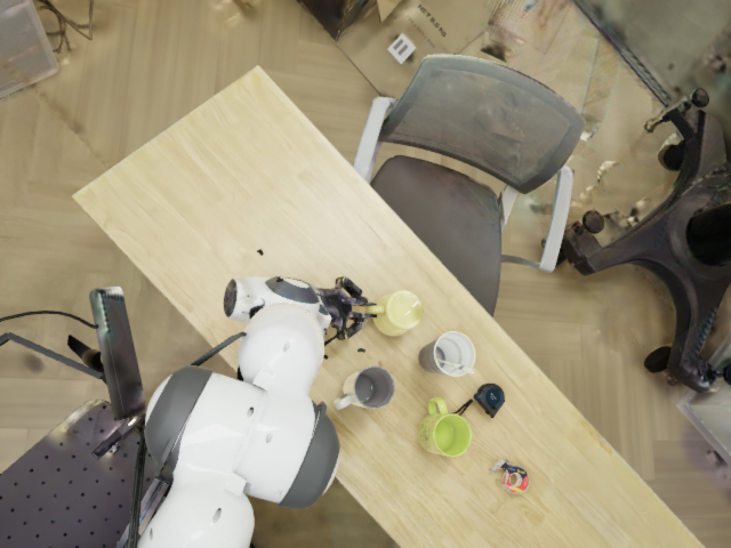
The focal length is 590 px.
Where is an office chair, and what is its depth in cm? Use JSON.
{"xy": [467, 107], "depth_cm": 145.4}
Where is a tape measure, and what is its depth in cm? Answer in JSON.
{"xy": [486, 400], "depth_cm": 131.0}
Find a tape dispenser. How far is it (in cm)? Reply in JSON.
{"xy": [503, 462], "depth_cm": 130.5}
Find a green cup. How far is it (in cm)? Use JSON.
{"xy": [439, 428], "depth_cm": 128.9}
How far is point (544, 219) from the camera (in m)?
2.299
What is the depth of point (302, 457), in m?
0.622
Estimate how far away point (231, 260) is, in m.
1.260
